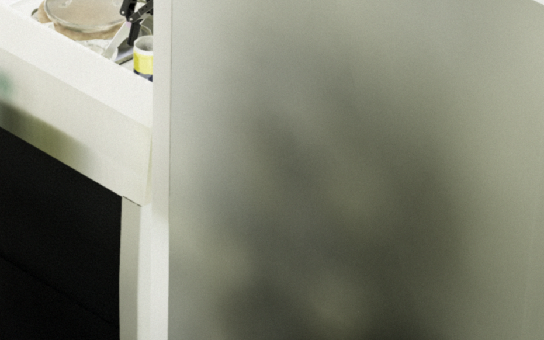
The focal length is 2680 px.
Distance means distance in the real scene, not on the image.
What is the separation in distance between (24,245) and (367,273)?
34.42 inches

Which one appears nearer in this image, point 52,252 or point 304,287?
point 304,287

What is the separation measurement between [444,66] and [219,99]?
47.2cm

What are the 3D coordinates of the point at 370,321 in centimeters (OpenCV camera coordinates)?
(14.2, 21.9, 386.8)

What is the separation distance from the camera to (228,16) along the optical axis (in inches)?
150.79

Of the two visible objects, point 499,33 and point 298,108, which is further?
point 298,108

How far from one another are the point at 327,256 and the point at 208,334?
352 mm

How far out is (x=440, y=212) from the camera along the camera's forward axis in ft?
12.049

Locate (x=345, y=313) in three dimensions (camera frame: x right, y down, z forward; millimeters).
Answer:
(106, 209, 3901)

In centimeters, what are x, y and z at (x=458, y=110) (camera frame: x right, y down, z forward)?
(24.8, -8.0, 357.1)

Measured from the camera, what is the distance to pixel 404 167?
145.28 inches

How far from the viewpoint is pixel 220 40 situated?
386.4cm

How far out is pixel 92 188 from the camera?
4.294m

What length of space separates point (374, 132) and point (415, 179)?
8.9 centimetres

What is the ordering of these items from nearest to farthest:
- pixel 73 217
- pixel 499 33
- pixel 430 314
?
pixel 499 33 → pixel 430 314 → pixel 73 217

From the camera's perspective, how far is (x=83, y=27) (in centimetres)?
475.3

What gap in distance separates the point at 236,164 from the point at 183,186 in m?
0.142

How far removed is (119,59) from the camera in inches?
188.26

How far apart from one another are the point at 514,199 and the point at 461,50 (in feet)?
0.697

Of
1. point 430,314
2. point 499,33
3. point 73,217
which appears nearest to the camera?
point 499,33

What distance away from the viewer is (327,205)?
12.587 ft

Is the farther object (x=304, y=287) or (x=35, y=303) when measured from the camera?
(x=35, y=303)

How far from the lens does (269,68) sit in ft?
12.506
